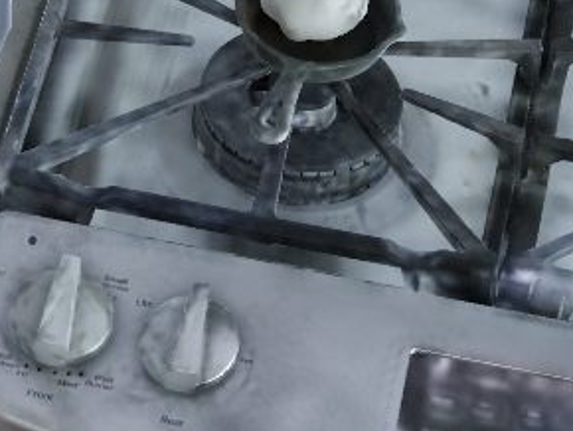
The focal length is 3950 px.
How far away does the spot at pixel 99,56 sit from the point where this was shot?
~2.25 m
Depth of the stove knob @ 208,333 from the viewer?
~2.07 m
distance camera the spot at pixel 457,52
~2.22 m
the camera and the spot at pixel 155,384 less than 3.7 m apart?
yes
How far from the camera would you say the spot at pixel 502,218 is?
~2.16 m
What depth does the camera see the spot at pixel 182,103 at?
~2.17 m
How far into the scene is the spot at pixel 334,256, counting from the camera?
~2.20 m
